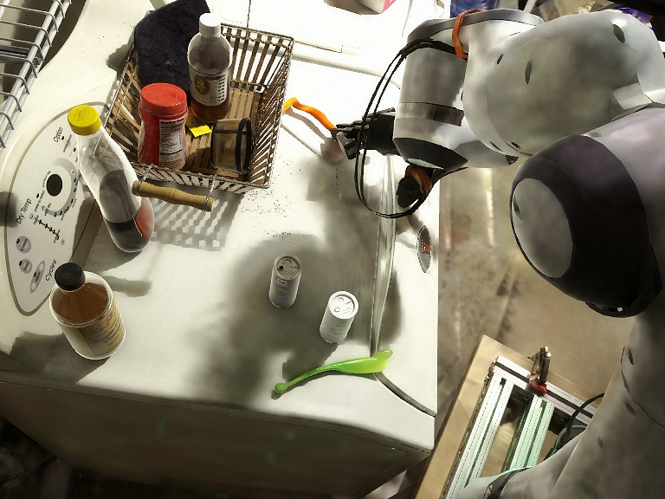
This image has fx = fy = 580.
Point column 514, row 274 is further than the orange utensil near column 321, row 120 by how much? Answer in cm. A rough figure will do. approximately 104 centimetres
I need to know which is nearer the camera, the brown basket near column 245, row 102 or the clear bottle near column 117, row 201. the clear bottle
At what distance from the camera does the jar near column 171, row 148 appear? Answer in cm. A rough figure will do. approximately 89 centimetres
